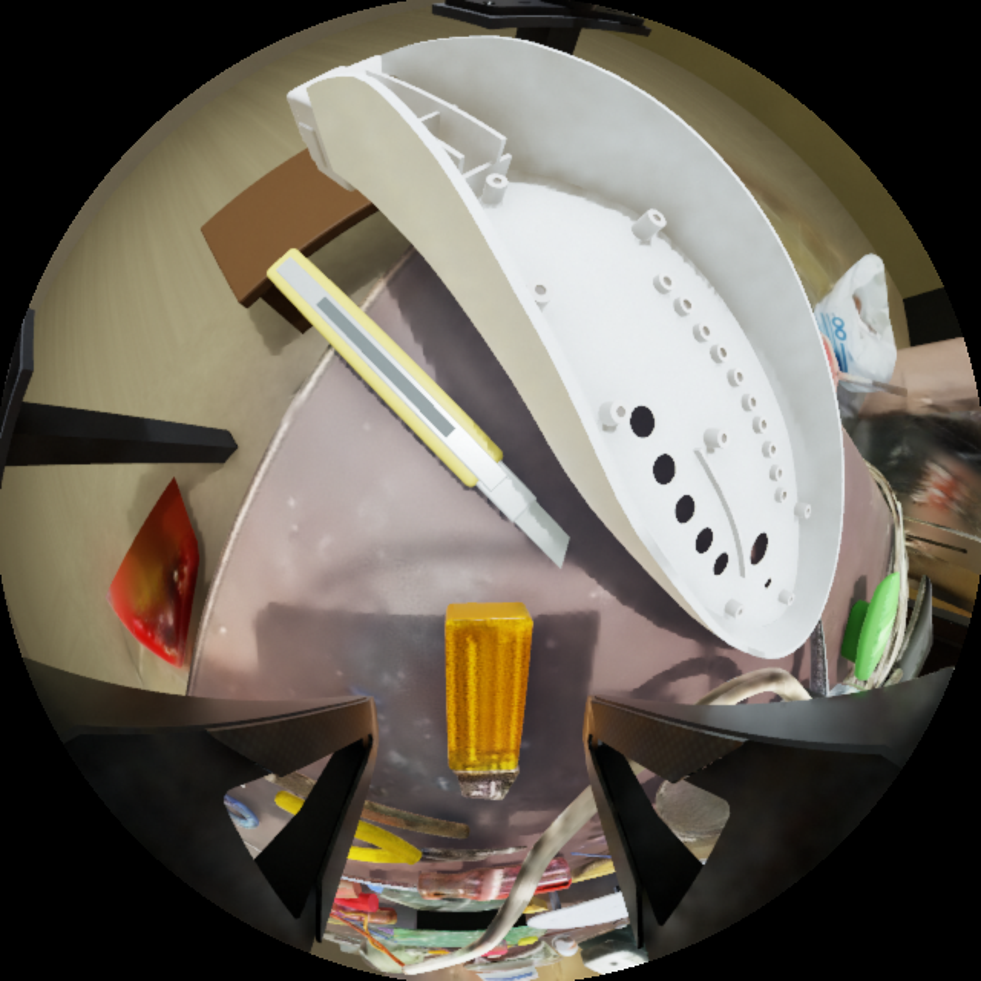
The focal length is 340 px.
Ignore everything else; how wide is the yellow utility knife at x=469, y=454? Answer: 13 millimetres
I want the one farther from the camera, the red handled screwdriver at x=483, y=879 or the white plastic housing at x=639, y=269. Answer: The red handled screwdriver
